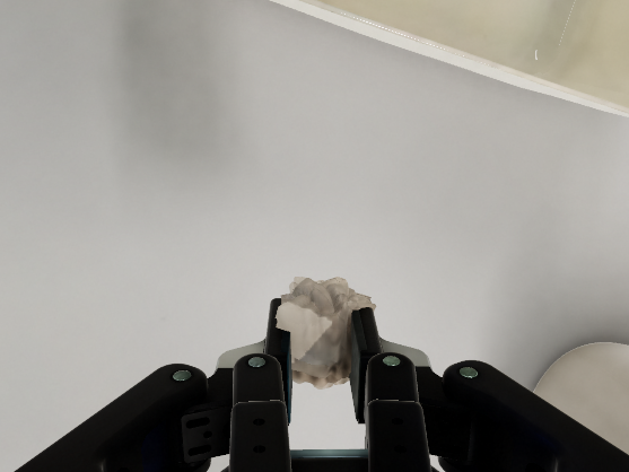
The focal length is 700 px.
So which is further, the surface at 270,416 or the surface at 450,139?
(1) the surface at 270,416
(2) the surface at 450,139
2

So which is further, the surface at 514,306 or the crumpled white ball at 325,330?
(1) the surface at 514,306
(2) the crumpled white ball at 325,330
1

So which is further, the surface at 314,88 or the surface at 591,331?
(1) the surface at 314,88
(2) the surface at 591,331
2

So which is further, the surface at 427,2 or the surface at 501,307?
(1) the surface at 501,307
(2) the surface at 427,2
1

In three-dimensional space, how far apart are the surface at 501,307 and the crumpled white ball at 325,330?
(1) 255 mm
(2) 152 mm
(3) 91 mm
(4) 426 mm
1

